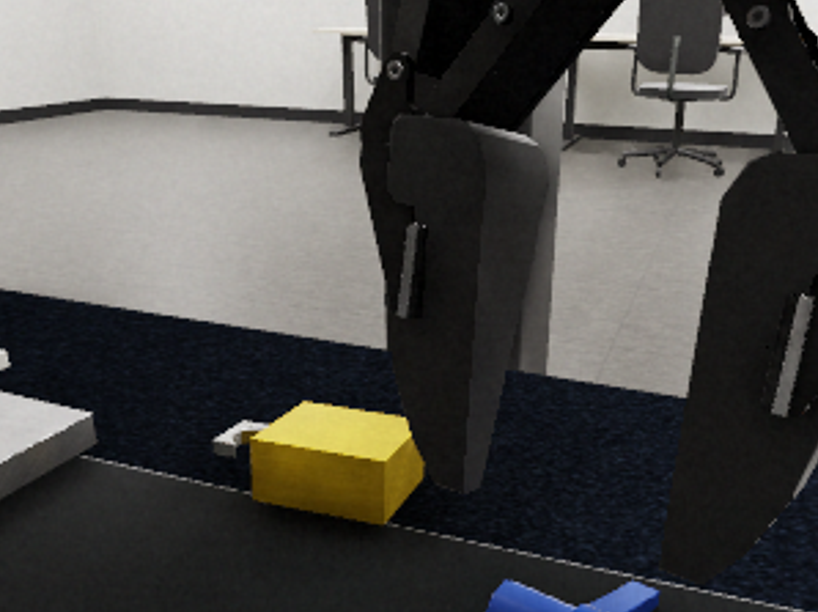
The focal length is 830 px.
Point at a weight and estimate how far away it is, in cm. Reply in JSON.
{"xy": [371, 467], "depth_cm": 24.2}
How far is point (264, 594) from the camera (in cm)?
22.0
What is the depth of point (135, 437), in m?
0.304
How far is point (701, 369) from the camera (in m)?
0.158
